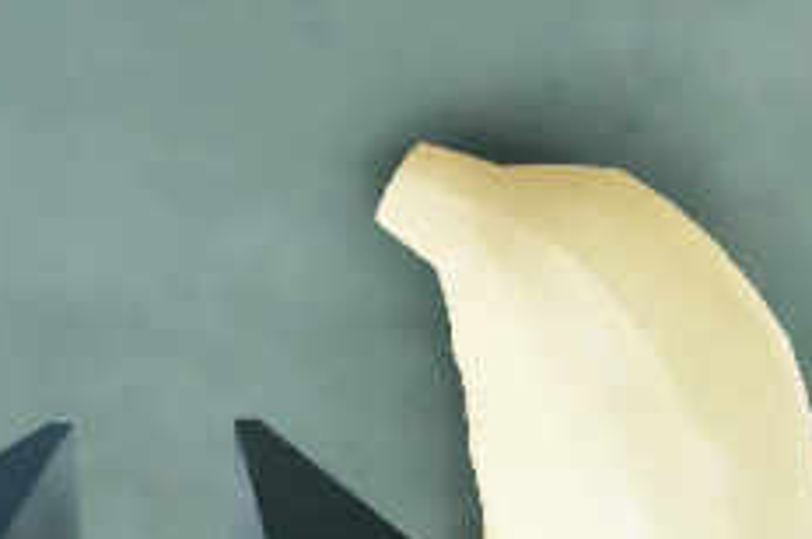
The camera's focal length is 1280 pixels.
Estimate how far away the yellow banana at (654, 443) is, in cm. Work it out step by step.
Actual span ≈ 3.5 cm
Endpoints: (480, 493), (807, 401)
Span in the image = √((807 - 480)² + (493 - 401)²) = 340 px
Depth = focal length × actual span / span in the image = 1280 × 3.5 / 340 = 13.2 cm
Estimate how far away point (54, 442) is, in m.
0.076
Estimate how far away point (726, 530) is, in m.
0.127
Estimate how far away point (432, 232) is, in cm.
13.9
